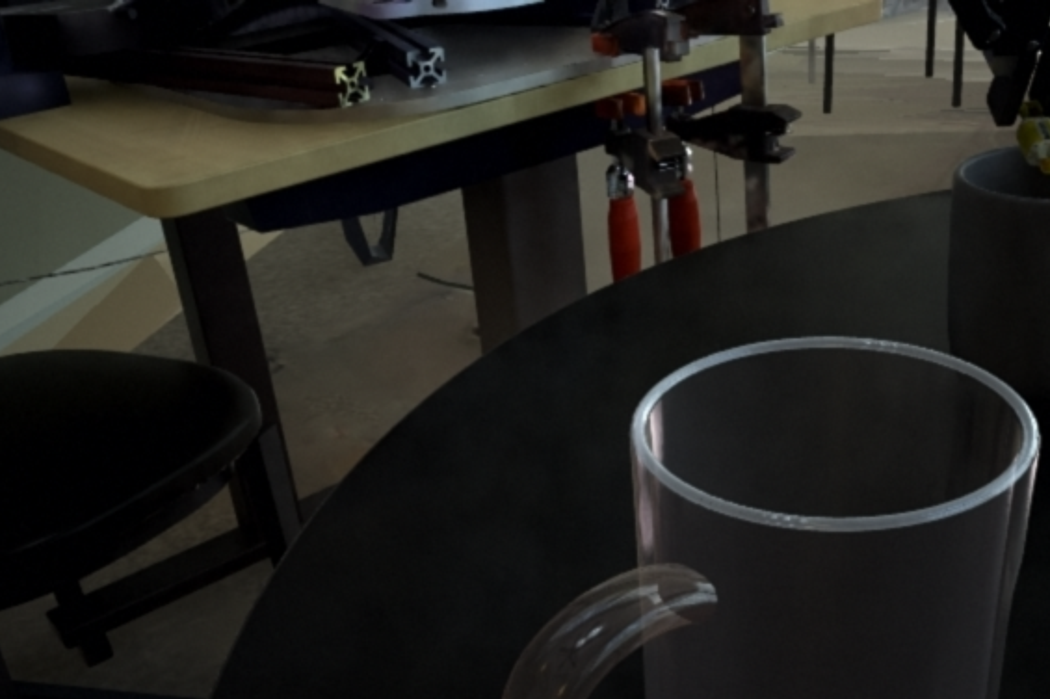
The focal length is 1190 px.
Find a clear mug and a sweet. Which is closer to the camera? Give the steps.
Clear mug: at (868, 653), depth ~ 23.9 cm
Sweet: at (1037, 132), depth ~ 52.4 cm
Depths: 23.9 < 52.4
Answer: clear mug
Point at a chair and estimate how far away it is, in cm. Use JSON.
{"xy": [127, 461], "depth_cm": 120.1}
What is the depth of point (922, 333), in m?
0.64
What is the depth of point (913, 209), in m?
0.82
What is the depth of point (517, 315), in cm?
98.6
